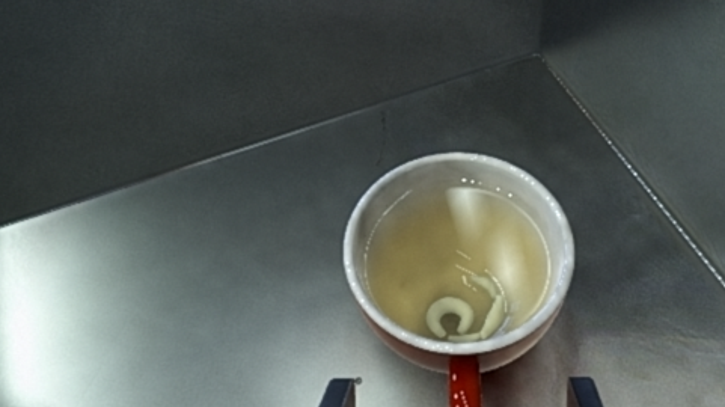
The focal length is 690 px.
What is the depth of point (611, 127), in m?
0.381
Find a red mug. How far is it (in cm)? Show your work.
Pixel: (478, 238)
Endpoints: (395, 169), (527, 351)
Span in the image = sqrt((527 - 395)^2 + (351 - 169)^2) = 225 px
True span ≈ 9.4 cm
Depth = focal length * true span / span in the image = 690 * 9.4 / 225 = 28.8 cm
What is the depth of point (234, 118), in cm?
37.2
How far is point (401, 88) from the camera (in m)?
0.409
